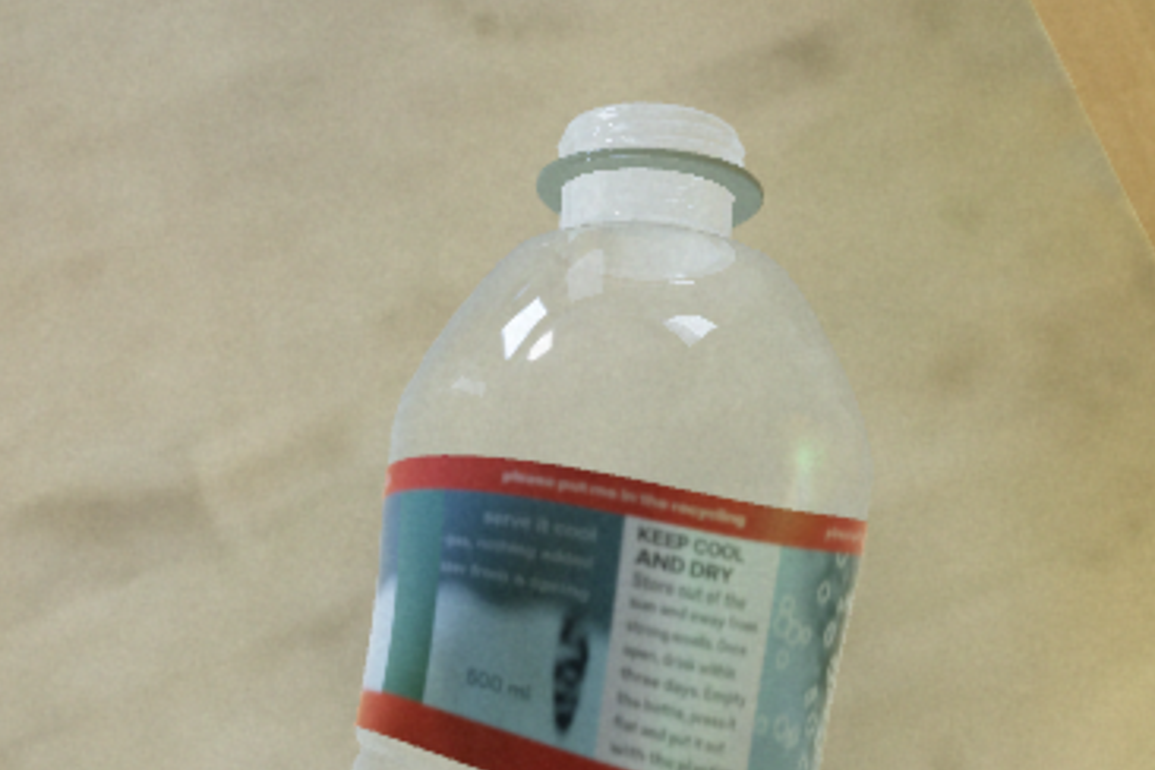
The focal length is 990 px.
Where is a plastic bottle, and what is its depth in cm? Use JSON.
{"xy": [601, 639], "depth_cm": 11.7}
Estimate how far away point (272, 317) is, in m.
0.21
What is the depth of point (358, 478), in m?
0.21
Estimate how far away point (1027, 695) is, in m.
0.20
